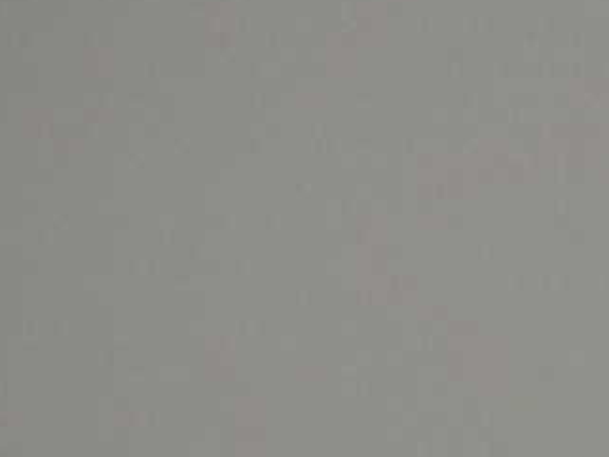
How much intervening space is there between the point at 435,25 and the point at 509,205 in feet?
0.172

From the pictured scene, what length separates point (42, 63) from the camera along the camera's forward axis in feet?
1.939

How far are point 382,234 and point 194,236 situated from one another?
25mm

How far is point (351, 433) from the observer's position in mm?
517

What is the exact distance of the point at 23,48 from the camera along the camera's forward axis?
59.4 cm

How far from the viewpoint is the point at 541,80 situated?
0.604m

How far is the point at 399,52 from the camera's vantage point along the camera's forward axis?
60.7 centimetres

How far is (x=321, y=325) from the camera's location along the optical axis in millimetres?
538

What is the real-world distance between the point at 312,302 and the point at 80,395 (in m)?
0.040

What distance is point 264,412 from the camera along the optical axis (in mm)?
518

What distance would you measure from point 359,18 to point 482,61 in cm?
2.0

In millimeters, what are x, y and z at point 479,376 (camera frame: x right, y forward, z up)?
(22, 532, -19)

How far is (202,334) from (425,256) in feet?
0.126

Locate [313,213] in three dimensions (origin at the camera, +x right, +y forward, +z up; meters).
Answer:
(0.001, 0.563, 0.002)

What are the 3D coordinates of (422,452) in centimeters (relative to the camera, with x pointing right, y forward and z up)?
(1.4, 51.5, -2.7)

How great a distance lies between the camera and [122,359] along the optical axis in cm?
52.5

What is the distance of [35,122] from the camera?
0.576 m
